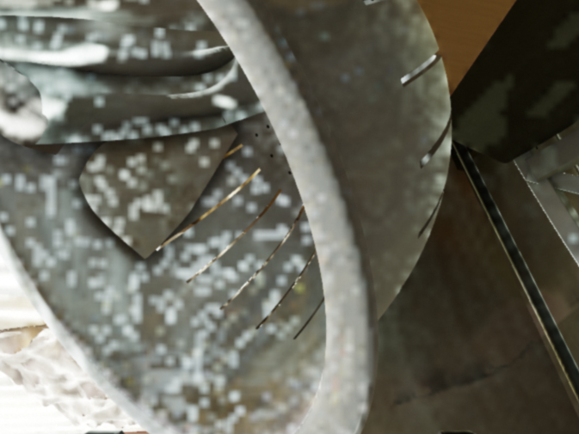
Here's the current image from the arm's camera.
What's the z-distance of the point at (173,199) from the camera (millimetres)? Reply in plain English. From the viewpoint of this photo, the point at (173,199) is 362 millimetres away.
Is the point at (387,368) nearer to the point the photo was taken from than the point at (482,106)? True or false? false
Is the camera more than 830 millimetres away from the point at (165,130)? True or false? false
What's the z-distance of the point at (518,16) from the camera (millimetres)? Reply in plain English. The distance from the camera to the point at (518,16) is 694 millimetres.
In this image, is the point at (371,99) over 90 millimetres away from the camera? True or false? true
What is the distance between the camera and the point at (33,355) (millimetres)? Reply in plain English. Relative to the camera, the point at (33,355) sits at a depth of 599 millimetres.
